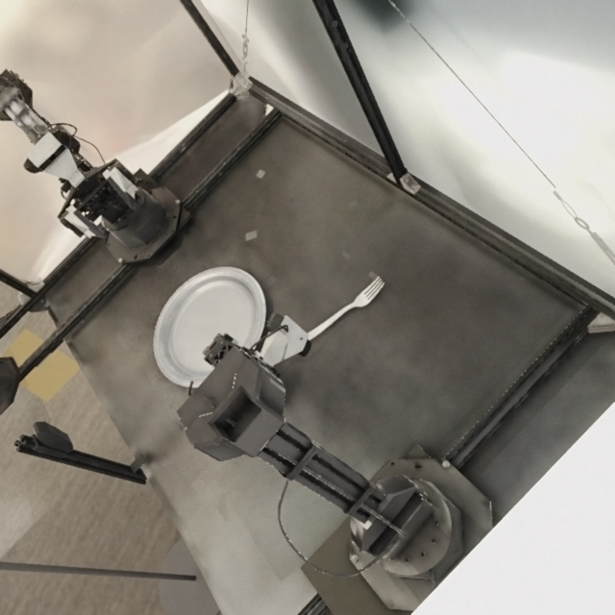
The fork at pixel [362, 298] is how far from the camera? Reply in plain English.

105.8 cm or so.

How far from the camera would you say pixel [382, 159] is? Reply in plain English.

Close to 118.4 cm.

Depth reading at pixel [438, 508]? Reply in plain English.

The camera is 75.4 cm from pixel [438, 508].

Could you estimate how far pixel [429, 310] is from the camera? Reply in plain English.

That's 99.7 cm.

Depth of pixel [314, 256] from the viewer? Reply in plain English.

Its depth is about 115.2 cm.

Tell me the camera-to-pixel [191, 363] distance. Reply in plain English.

116.3 cm, roughly.

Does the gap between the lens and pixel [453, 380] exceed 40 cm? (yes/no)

Yes.

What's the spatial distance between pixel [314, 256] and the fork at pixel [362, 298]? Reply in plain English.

roughly 15.4 cm

